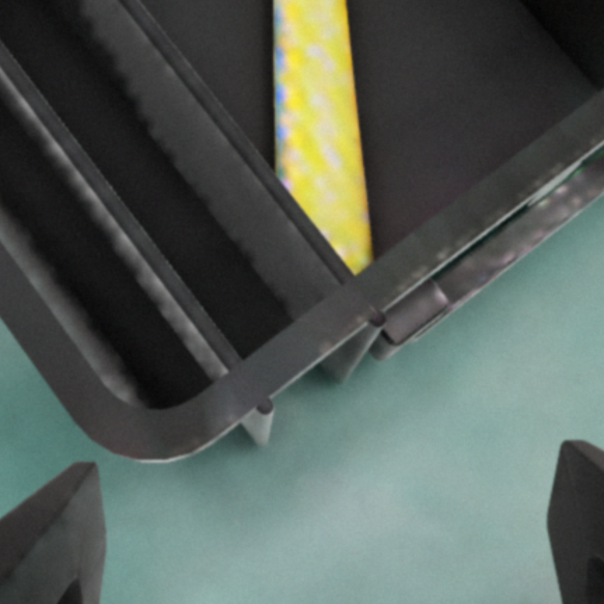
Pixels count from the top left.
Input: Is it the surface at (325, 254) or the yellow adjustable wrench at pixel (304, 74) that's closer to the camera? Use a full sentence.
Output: In the depth comparison of the surface at (325, 254) and the yellow adjustable wrench at pixel (304, 74), the closer one is the surface at (325, 254).
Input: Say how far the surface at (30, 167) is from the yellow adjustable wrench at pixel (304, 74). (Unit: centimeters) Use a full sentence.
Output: Measured in 3D, the distance from the surface at (30, 167) to the yellow adjustable wrench at pixel (304, 74) is 9.7 cm.
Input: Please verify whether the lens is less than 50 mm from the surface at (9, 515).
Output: No.
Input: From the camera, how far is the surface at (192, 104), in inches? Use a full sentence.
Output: The range from the camera to the surface at (192, 104) is 8.8 in.
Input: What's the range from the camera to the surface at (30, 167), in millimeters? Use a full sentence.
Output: In camera coordinates, the surface at (30, 167) has a depth of 300 mm.
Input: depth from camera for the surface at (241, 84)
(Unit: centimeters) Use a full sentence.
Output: The estimated depth of the surface at (241, 84) from the camera is 31.1 cm.
